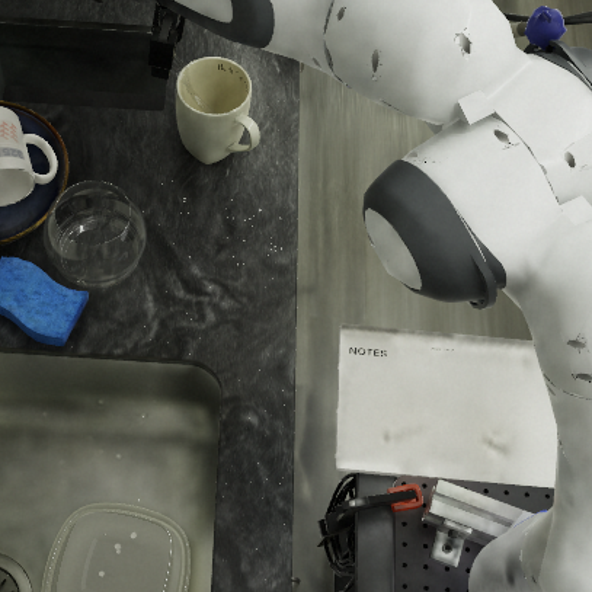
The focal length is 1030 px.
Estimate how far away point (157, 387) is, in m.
1.298
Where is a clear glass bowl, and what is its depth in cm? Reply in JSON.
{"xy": [88, 220], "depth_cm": 129.4}
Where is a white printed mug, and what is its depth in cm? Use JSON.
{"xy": [3, 144], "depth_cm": 124.2}
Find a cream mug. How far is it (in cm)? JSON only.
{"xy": [211, 137], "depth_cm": 128.0}
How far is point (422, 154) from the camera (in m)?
0.722
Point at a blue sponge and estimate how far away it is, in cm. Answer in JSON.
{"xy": [48, 298], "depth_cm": 122.4}
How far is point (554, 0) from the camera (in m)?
2.661
